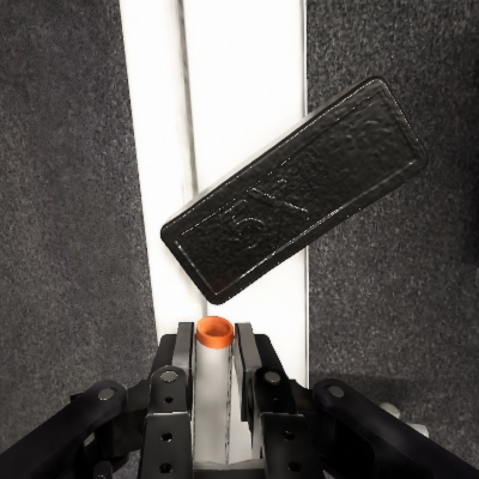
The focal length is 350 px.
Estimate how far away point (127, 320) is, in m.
1.205
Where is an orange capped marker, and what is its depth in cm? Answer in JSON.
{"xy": [211, 370], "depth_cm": 15.0}
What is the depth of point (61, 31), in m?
1.027
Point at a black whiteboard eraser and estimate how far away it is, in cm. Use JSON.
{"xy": [262, 222], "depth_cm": 16.9}
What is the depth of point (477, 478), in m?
0.078
